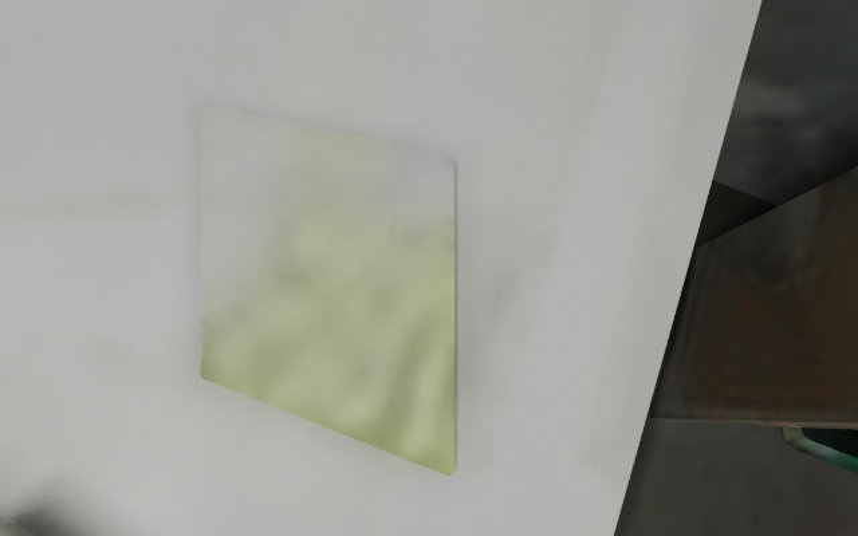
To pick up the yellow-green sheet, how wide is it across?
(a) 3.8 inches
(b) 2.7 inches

(b)

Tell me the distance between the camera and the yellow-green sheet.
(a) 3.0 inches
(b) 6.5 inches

(b)

